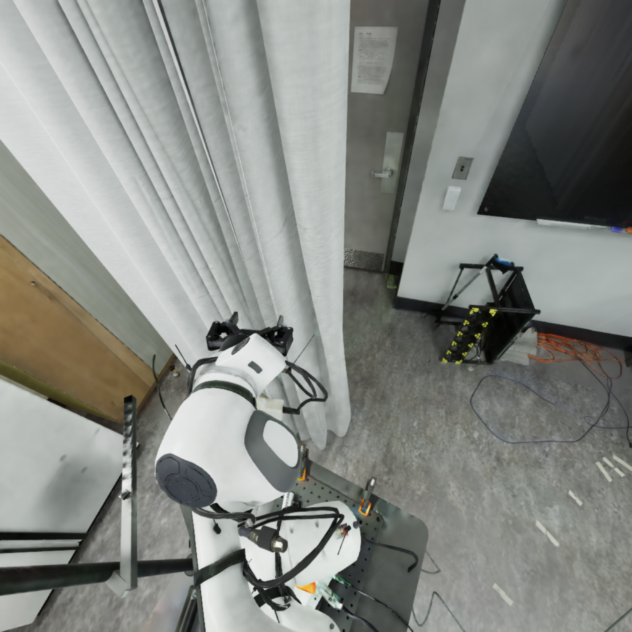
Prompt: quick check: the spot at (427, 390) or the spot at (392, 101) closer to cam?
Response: spot at (392, 101)

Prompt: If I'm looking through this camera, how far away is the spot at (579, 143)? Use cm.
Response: 125

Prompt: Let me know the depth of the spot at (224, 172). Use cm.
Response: 51

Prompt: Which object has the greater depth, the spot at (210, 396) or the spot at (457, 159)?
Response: spot at (457, 159)

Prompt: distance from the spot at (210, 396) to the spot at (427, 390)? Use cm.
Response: 198

